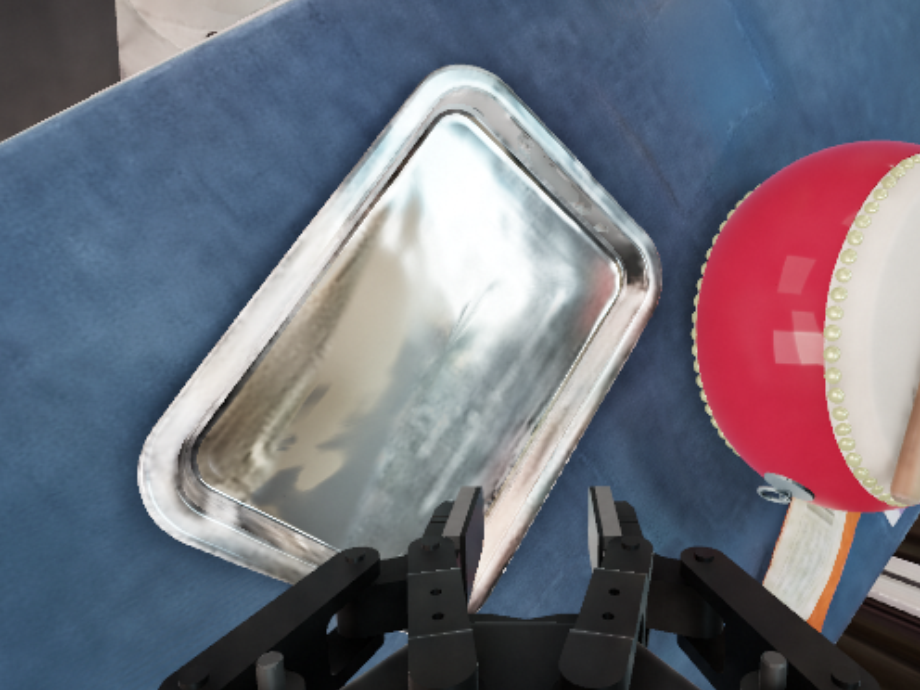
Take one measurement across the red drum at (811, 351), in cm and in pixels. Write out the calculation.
Physical size ~ 21.5 cm
Opposite edges: (780, 502), (855, 143)
Size in the image = sqrt((855 - 780)**2 + (502 - 143)**2) = 367 px
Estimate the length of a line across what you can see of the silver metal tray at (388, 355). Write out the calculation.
Physical size ~ 25.0 cm
Opposite edges: (272, 577), (582, 164)
Size in the image = sqrt((582 - 272)**2 + (577 - 164)**2) = 516 px
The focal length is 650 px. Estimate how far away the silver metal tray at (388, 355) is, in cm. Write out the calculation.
Depth = focal length * physical size / size in the image = 650 * 25.0 / 516 = 31.5 cm
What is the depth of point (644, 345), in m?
0.410
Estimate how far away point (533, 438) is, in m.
0.367
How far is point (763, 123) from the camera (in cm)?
45.2
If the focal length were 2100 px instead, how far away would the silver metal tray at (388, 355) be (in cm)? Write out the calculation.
Depth = focal length * physical size / size in the image = 2100 * 25.0 / 516 = 101.7 cm
